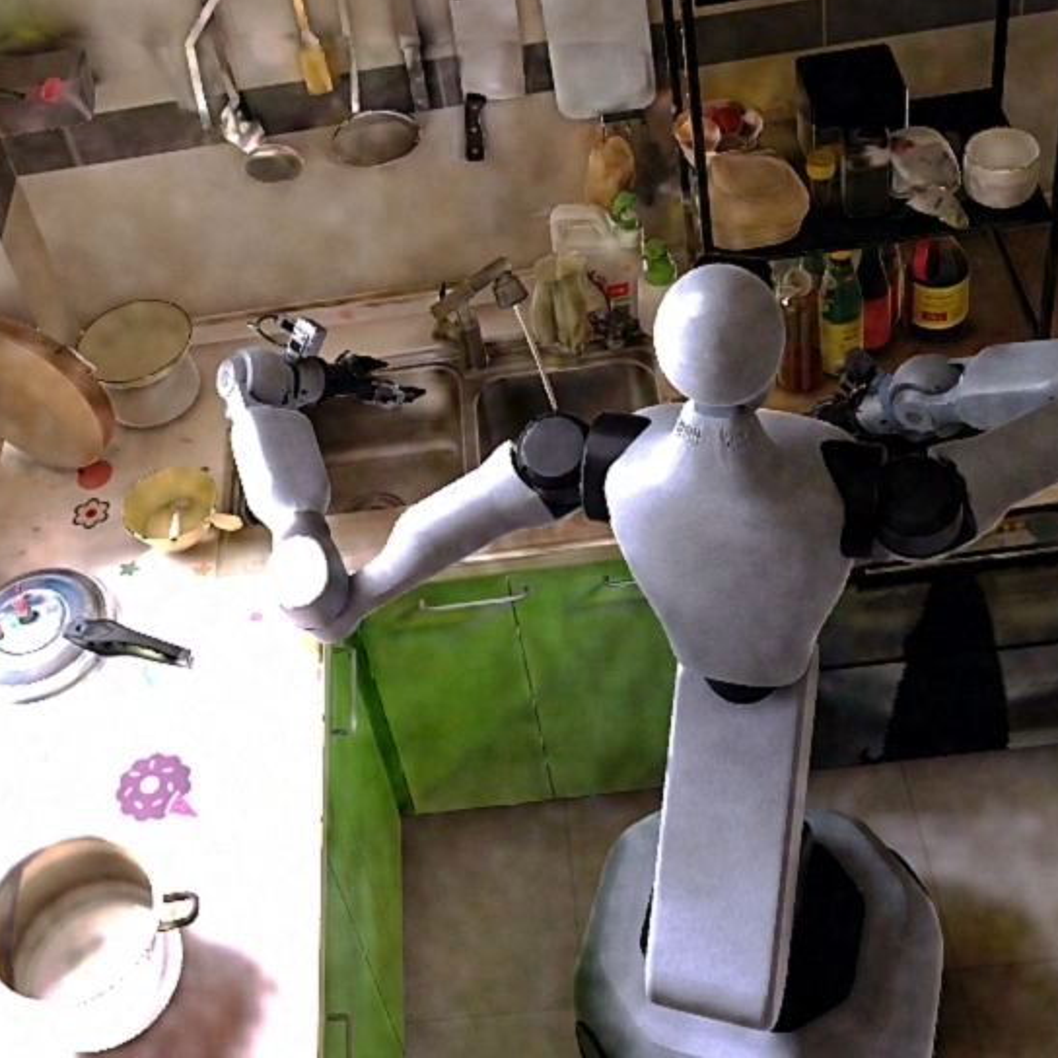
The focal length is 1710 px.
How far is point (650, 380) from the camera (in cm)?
285.1
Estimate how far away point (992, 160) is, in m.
2.537
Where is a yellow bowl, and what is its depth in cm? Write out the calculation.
Pixel: (154, 518)
Edge pixels: (126, 526), (217, 492)
Span in the image = √((217 - 126)² + (526 - 492)²) = 97 px
Physical span ≈ 15.1 cm
Depth = focal length × physical span / span in the image = 1710 × 15.1 / 97 = 266.2 cm
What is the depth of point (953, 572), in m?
2.643
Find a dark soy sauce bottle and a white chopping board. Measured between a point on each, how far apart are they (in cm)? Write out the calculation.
Dark soy sauce bottle: at (946, 319), depth ≈ 269.1 cm
White chopping board: at (621, 59), depth ≈ 267.6 cm
Difference across the image ≈ 65.4 cm
Depth difference = 269.1 - 267.6 = 1.5 cm
Total distance = √(difference across the image² + depth difference²) = √(65.4² + 1.5²) = 65.4 cm
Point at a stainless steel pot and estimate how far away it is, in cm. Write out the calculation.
Pixel: (84, 975)
Edge pixels: (2, 866), (166, 1003)
Span in the image = √((166 - 2)² + (1003 - 866)²) = 214 px
Physical span ≈ 26.5 cm
Depth = focal length × physical span / span in the image = 1710 × 26.5 / 214 = 211.8 cm
